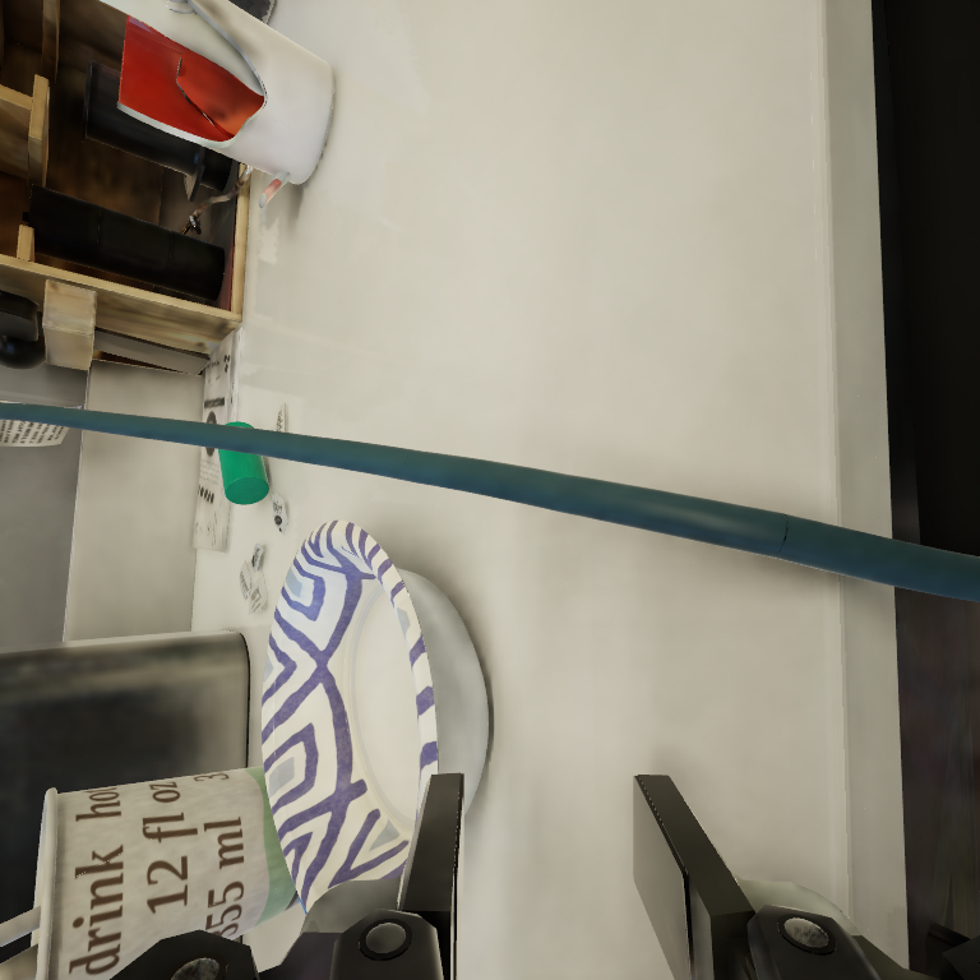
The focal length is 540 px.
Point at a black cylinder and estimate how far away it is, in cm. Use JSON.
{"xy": [188, 260], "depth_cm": 49.0}
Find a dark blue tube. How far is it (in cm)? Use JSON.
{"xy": [637, 505], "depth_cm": 10.6}
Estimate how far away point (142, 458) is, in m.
0.54
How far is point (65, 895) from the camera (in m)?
0.19
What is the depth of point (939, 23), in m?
0.15
